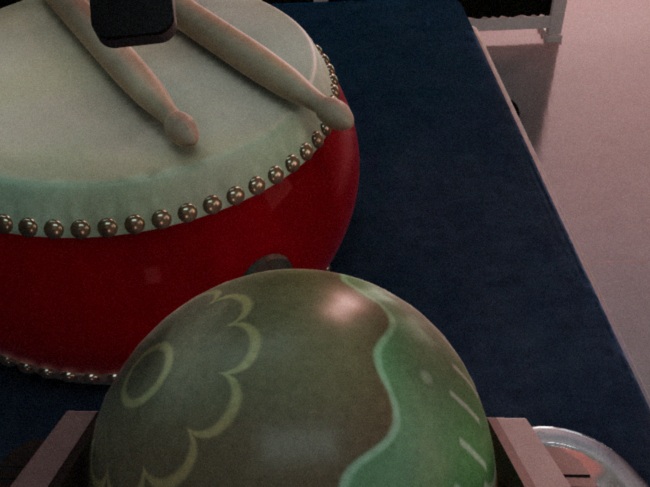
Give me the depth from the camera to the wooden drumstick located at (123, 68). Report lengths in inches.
About 15.4 inches.
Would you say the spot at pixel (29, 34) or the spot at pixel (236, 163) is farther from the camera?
The spot at pixel (29, 34).
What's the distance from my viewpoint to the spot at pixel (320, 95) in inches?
About 14.8 inches.
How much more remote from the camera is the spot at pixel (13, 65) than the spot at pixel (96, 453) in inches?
About 12.0 inches.
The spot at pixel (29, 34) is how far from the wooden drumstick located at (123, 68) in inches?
About 3.7 inches.
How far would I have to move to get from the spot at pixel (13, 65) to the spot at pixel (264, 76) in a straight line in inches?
About 5.2 inches.
